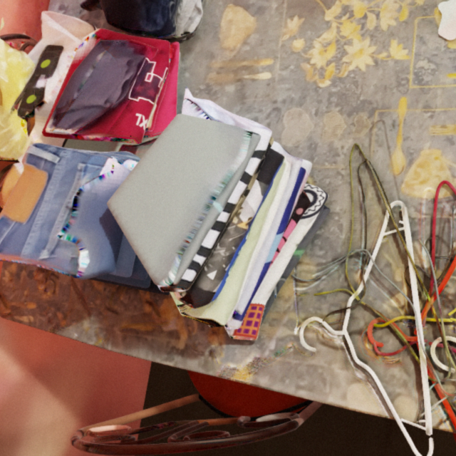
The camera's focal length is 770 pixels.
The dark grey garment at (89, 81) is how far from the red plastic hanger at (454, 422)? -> Around 0.835 metres
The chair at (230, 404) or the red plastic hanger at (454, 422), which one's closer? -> The red plastic hanger
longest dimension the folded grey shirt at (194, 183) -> Around 0.219 metres
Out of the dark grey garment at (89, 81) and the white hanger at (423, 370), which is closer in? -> The white hanger
